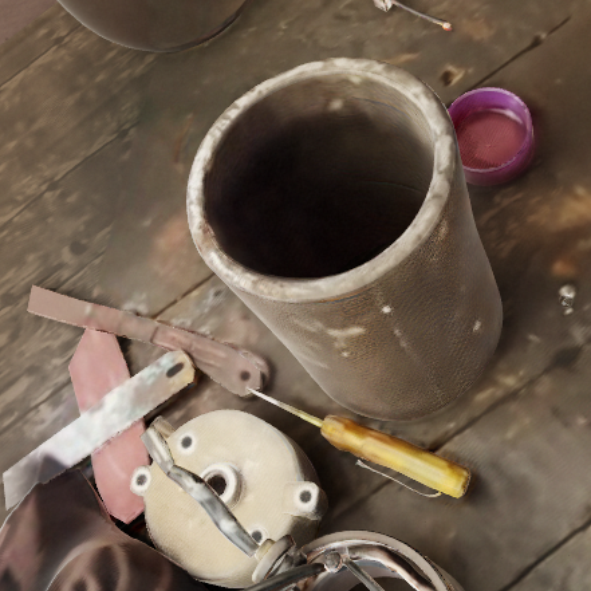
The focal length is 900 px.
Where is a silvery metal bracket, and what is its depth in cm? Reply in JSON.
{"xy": [158, 374], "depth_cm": 50.9}
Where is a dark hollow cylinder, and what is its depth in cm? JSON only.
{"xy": [397, 323], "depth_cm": 35.8}
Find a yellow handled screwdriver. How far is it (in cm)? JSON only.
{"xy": [377, 448], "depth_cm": 44.5}
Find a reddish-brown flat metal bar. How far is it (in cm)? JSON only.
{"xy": [106, 320], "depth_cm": 54.3}
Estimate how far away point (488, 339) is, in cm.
44.3
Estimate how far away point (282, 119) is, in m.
0.394
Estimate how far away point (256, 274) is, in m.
0.340
